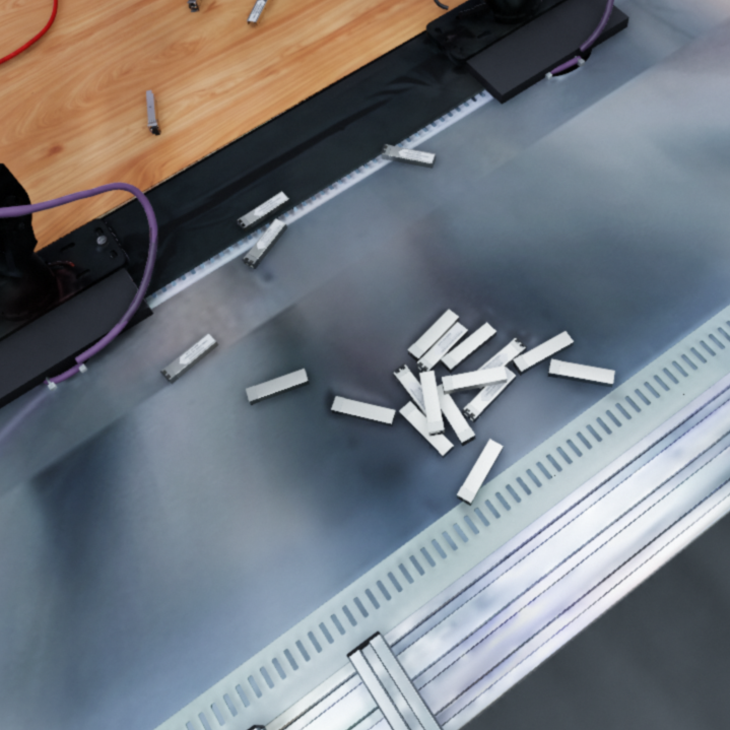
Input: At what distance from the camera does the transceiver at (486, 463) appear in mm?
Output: Roughly 695 mm
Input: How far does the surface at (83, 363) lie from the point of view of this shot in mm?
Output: Roughly 793 mm
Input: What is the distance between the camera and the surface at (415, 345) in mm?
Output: Roughly 749 mm
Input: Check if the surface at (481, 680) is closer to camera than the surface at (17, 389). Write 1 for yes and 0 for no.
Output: 1
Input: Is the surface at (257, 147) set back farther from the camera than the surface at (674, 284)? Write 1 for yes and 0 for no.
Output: 1
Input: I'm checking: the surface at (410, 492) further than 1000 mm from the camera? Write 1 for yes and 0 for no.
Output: 0
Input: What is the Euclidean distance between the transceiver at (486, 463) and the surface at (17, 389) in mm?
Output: Roughly 442 mm
